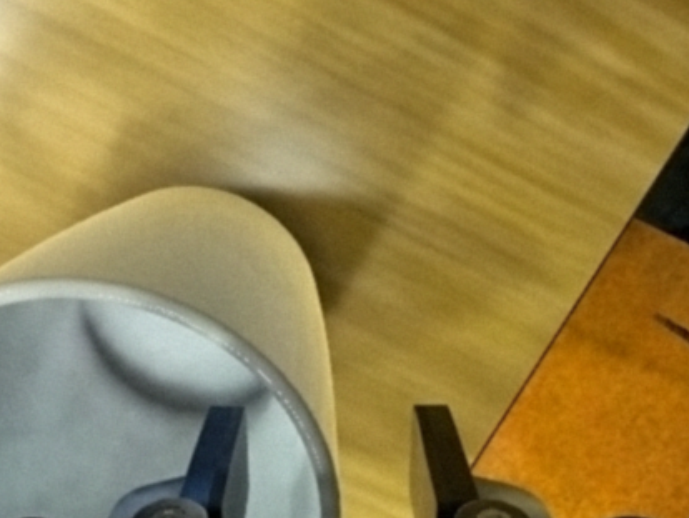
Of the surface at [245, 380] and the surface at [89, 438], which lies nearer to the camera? The surface at [89, 438]
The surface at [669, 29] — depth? 228 mm
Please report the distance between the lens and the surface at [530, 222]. 243 mm
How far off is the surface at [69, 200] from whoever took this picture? 238 mm
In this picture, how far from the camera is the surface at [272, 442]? 214 mm
